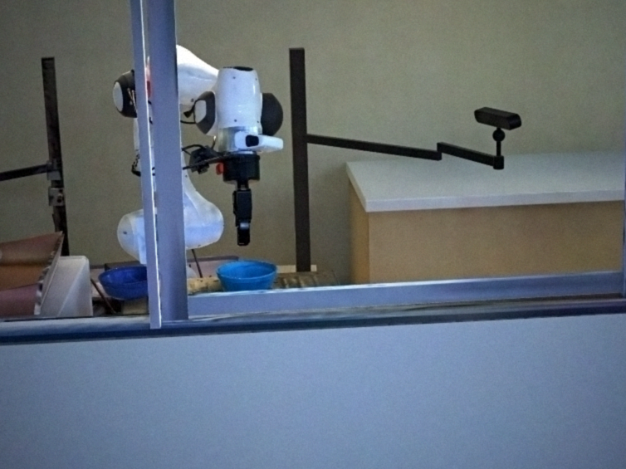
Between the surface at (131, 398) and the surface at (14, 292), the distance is 1 ft.
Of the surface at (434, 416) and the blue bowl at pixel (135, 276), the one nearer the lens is the surface at (434, 416).
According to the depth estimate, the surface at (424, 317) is 7 ft from the camera.
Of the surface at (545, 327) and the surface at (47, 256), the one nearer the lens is the surface at (545, 327).
